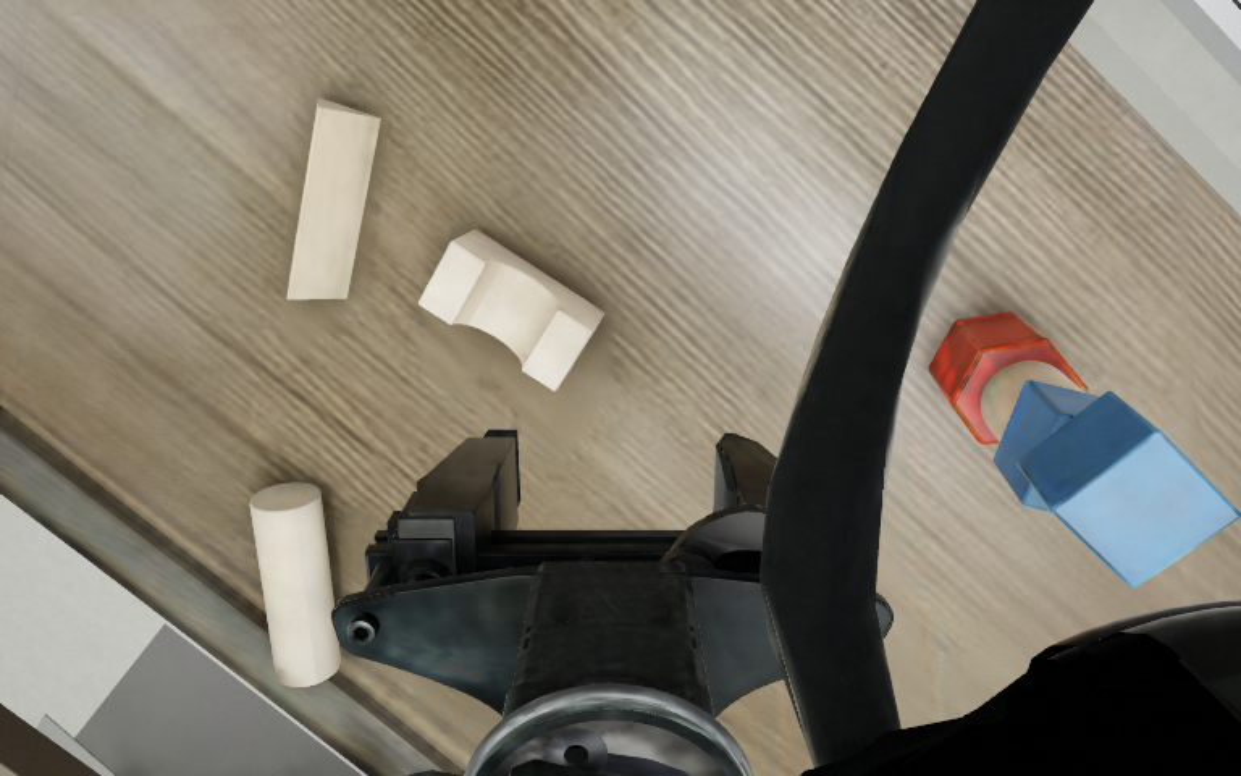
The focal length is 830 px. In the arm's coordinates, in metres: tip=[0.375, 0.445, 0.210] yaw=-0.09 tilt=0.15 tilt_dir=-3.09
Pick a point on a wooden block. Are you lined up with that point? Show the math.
Wooden block: pixel (545, 307)
Where the gripper would land: (662, 343)
Error right in the image ≈ -0.043 m
Error up in the image ≈ 0.017 m
Image right, in the arm's axes = (cos(yaw), sin(yaw)) = (cos(-0.09), sin(-0.09)) = (0.996, -0.090)
Image up, in the arm's axes = (-sin(yaw), cos(yaw)) = (0.090, 0.996)
Move = error right · image right + error up · image up = -0.043 · (0.996, -0.090) + 0.017 · (0.090, 0.996) = (-0.041, 0.021) m
New position = tip + move = (0.375, 0.445) + (-0.041, 0.021) = (0.334, 0.466) m
Length of the move = √((-0.041)² + 0.021²) = 0.046 m
Lined up (within 0.02 m)? 0.046 ≥ 0.02, so no
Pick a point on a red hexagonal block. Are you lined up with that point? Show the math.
Red hexagonal block: pixel (959, 379)
Where the gripper would land: (662, 343)
Error right in the image ≈ 0.105 m
Error up in the image ≈ 0.002 m
Image right, in the arm's axes = (cos(yaw), sin(yaw)) = (cos(-0.09), sin(-0.09)) = (0.996, -0.090)
Image up, in the arm's axes = (-sin(yaw), cos(yaw)) = (0.090, 0.996)
Move = error right · image right + error up · image up = 0.105 · (0.996, -0.090) + 0.002 · (0.090, 0.996) = (0.105, -0.007) m
New position = tip + move = (0.375, 0.445) + (0.105, -0.007) = (0.480, 0.438) m
Length of the move = √(0.105² + (-0.007)²) = 0.105 m
Lined up (within 0.02 m)? 0.105 ≥ 0.02, so no
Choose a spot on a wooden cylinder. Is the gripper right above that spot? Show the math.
Wooden cylinder: pixel (309, 581)
Where the gripper would land: (662, 343)
Error right in the image ≈ -0.152 m
Error up in the image ≈ -0.109 m
Image right, in the arm's axes = (cos(yaw), sin(yaw)) = (cos(-0.09), sin(-0.09)) = (0.996, -0.090)
Image up, in the arm's axes = (-sin(yaw), cos(yaw)) = (0.090, 0.996)
Move = error right · image right + error up · image up = -0.152 · (0.996, -0.090) + (-0.109) · (0.090, 0.996) = (-0.161, -0.095) m
New position = tip + move = (0.375, 0.445) + (-0.161, -0.095) = (0.214, 0.350) m
Length of the move = √((-0.161)² + (-0.095)²) = 0.187 m
Lined up (within 0.02 m)? 0.187 ≥ 0.02, so no
